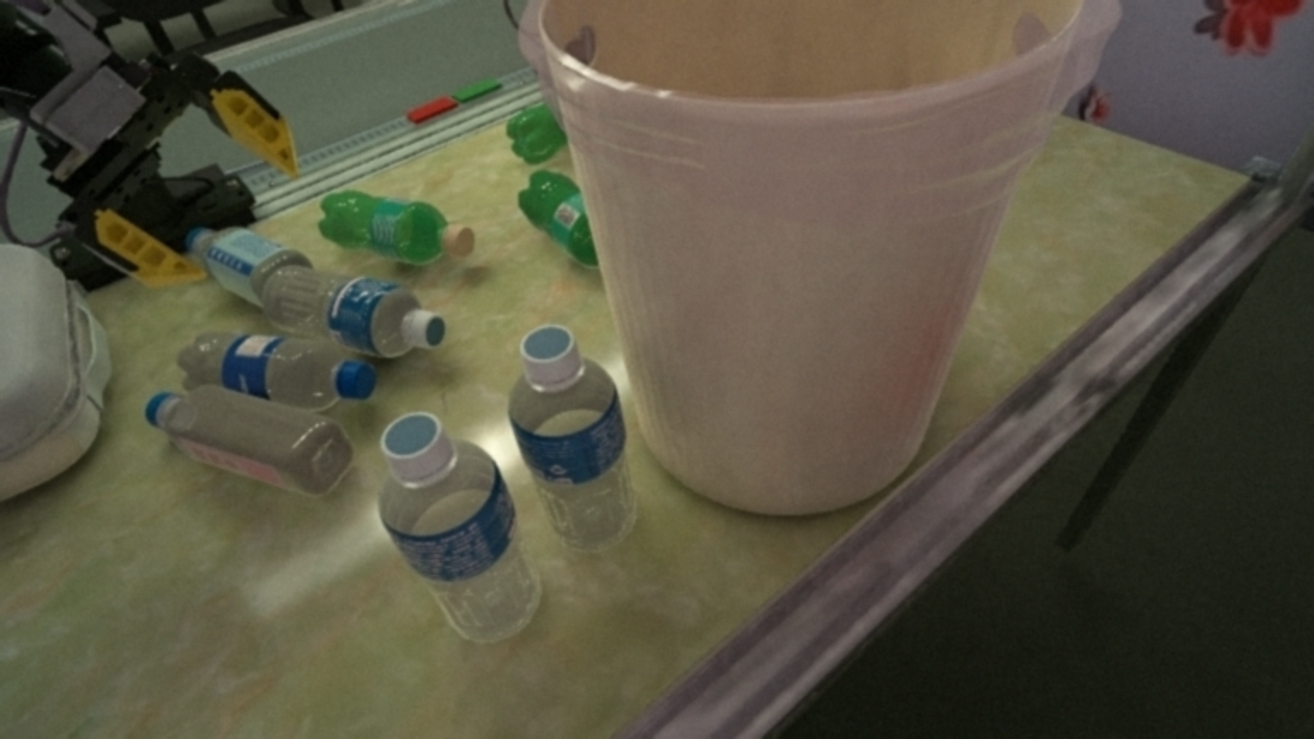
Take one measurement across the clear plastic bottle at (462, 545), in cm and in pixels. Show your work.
Real size ≈ 5.9 cm
Edge pixels: (412, 571), (516, 519)
Apparent size = √((516 - 412)² + (571 - 519)²) = 116 px
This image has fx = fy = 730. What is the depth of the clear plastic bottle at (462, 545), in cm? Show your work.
Depth = focal length × real size / apparent size = 730 × 5.9 / 116 = 37.1 cm
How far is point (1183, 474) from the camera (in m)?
1.36
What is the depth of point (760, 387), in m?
0.39
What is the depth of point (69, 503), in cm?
55.6
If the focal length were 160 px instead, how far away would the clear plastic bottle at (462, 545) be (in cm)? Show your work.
Depth = focal length × real size / apparent size = 160 × 5.9 / 116 = 8.1 cm
